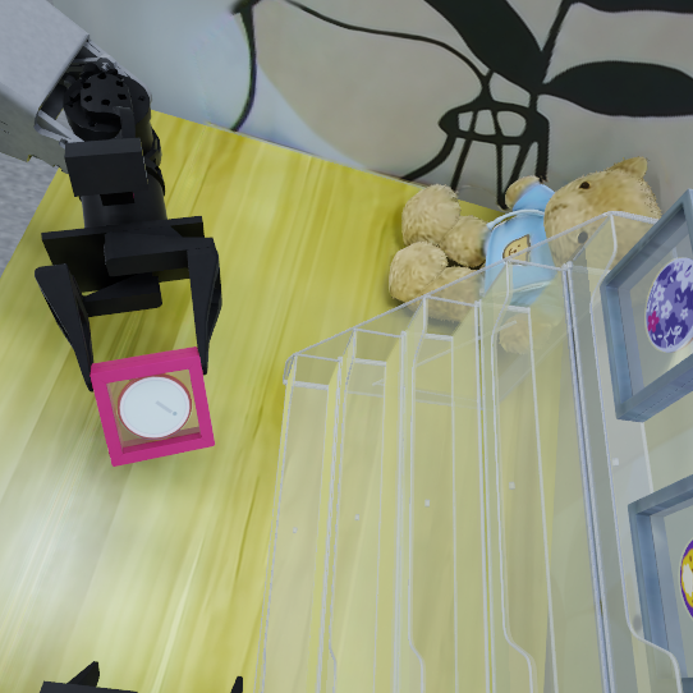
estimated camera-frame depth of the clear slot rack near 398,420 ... 564 millimetres
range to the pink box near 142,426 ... 471 millimetres
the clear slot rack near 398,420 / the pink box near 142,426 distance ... 201 millimetres
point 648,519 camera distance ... 402 millimetres
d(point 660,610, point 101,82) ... 514 millimetres
